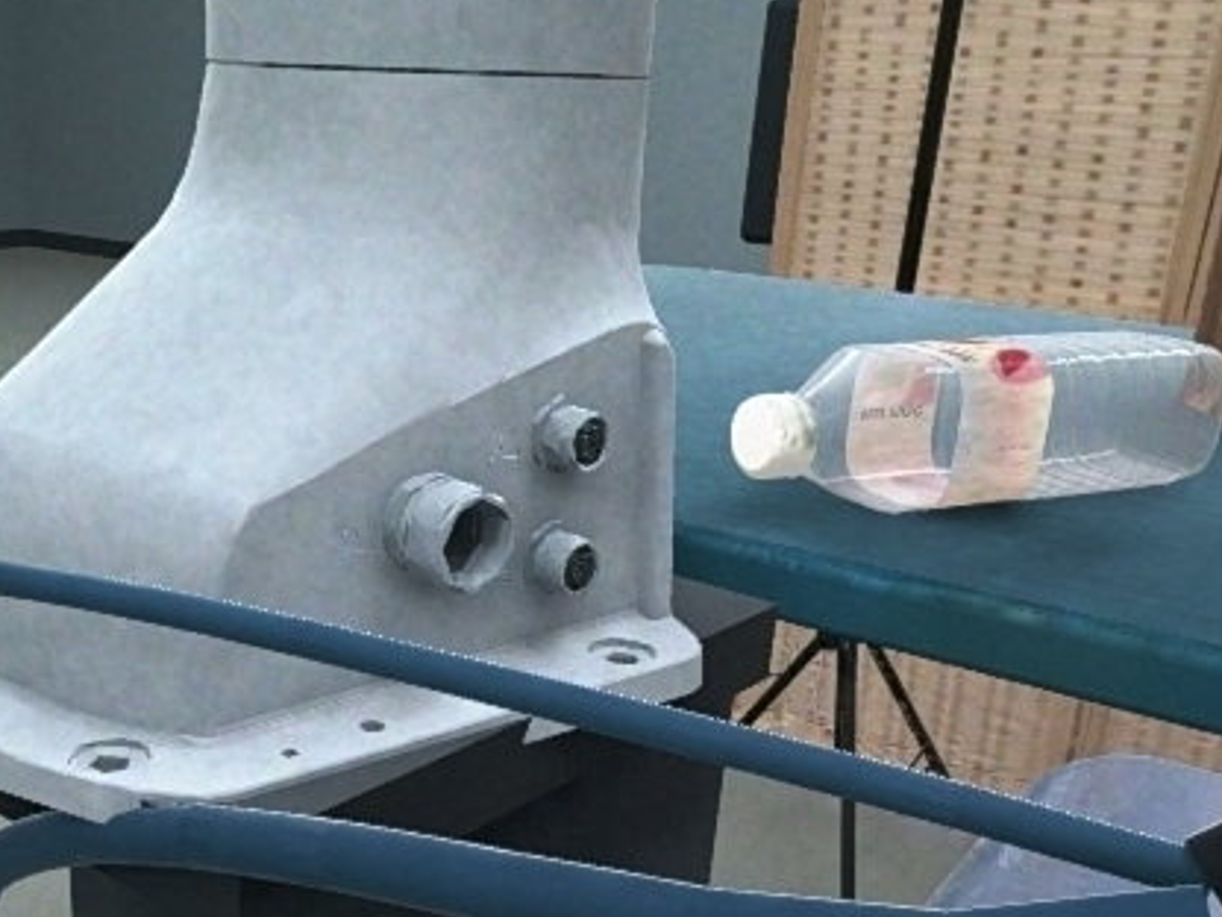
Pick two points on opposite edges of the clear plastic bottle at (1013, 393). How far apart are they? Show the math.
Actual span ~ 6.6 cm
Edge pixels: (1010, 335), (1020, 499)
Apparent span = sqrt((1020 - 1010)**2 + (499 - 335)**2) = 164 px
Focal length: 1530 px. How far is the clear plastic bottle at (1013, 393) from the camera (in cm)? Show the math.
Distance = focal length * actual span / apparent span = 1530 * 6.6 / 164 = 61.6 cm
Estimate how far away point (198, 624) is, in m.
0.262
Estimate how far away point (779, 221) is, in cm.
189.0
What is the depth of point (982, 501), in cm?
59.6
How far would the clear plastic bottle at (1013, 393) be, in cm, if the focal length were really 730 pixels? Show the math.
Distance = focal length * actual span / apparent span = 730 * 6.6 / 164 = 29.4 cm
